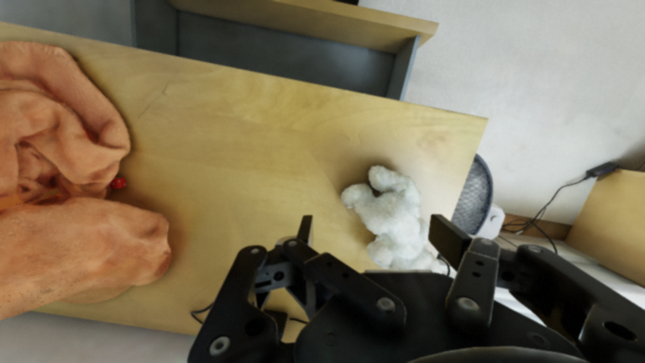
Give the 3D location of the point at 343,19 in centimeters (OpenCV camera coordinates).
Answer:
(5.4, -41.0, 53.3)

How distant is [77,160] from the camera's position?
272 millimetres

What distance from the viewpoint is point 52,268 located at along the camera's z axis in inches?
9.48

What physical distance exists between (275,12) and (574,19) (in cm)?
128.8

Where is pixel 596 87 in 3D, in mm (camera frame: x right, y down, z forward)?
(1277, -436, 980)

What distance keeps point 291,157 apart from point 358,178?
108 millimetres

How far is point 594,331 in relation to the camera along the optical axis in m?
0.062

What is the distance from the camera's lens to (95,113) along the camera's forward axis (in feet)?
0.967

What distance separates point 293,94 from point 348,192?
0.526ft

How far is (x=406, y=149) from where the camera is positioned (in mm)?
316

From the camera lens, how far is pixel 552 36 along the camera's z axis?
928mm

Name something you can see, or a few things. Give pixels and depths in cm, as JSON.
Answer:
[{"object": "power brick", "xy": [609, 164], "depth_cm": 104.8}, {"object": "white fluffy toy", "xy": [401, 201], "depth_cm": 25.9}]

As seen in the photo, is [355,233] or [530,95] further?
[530,95]

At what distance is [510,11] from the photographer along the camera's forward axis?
0.905 meters

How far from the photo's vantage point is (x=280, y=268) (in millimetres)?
105

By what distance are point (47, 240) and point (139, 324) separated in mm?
273

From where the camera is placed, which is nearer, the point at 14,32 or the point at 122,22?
the point at 14,32

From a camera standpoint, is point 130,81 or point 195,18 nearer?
point 130,81
